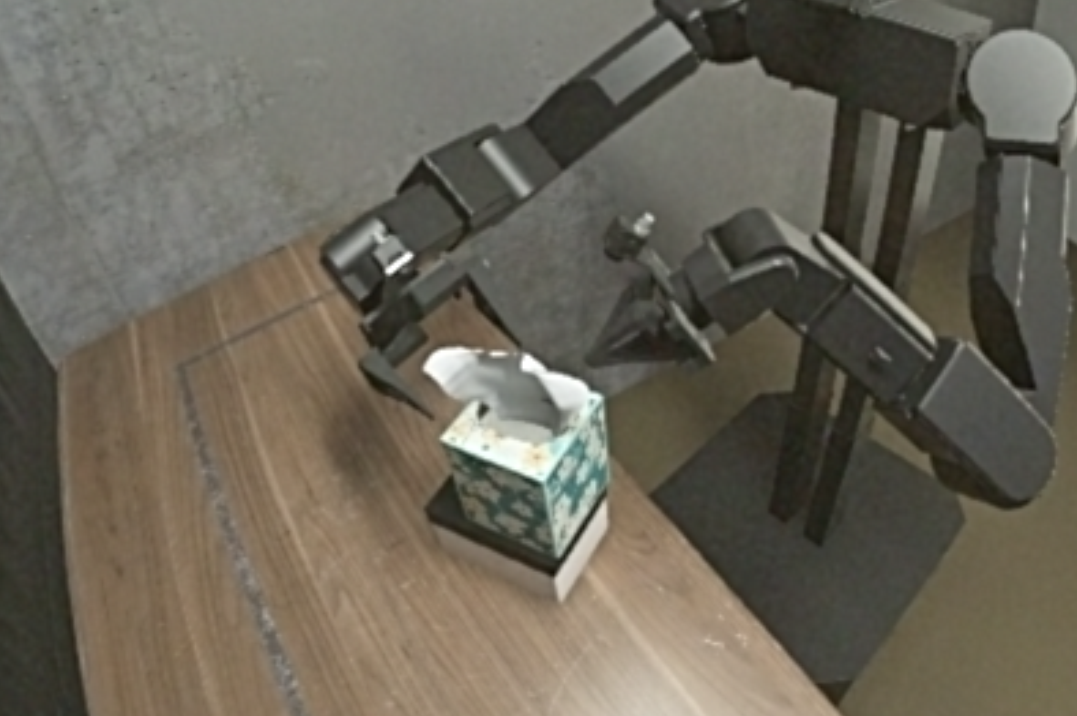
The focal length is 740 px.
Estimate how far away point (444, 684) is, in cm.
71.9
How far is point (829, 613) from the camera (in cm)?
137.6
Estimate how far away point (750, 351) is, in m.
2.263
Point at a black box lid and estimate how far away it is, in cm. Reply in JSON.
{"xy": [449, 504], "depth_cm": 77.6}
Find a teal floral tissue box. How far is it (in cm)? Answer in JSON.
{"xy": [528, 504], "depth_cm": 66.7}
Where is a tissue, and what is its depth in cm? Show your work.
Pixel: (504, 389)
Edges: (440, 352), (576, 416)
Size in the image = √((576 − 440)² + (416 − 352)²) = 150 px
Real size ≈ 13.3 cm
Distance = focal length × real size ÷ size in the image = 740 × 13.3 ÷ 150 = 65.6 cm
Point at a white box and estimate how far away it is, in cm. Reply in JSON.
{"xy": [504, 567], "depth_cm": 77.8}
